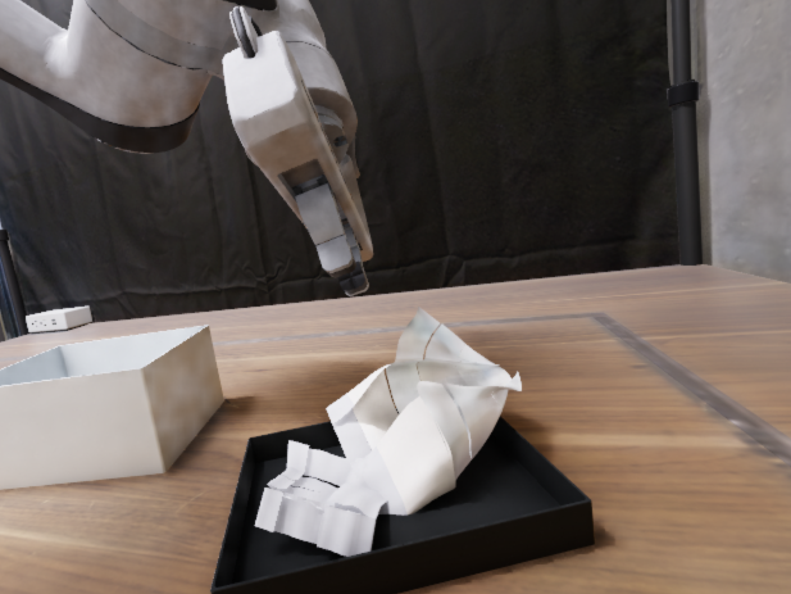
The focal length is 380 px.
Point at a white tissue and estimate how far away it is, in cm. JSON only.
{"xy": [442, 447], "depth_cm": 19.7}
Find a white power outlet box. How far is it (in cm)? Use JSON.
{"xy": [80, 317], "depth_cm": 98.9}
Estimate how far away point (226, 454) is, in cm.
28.2
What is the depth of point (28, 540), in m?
0.224
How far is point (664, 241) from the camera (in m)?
0.657
